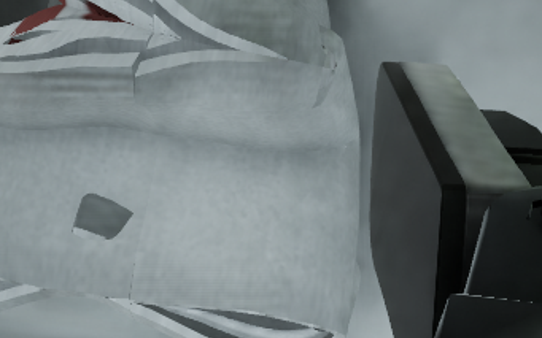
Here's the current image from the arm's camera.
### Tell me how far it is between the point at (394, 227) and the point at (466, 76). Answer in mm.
116

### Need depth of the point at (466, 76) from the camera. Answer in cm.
21.5

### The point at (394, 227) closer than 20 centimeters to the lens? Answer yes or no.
Yes

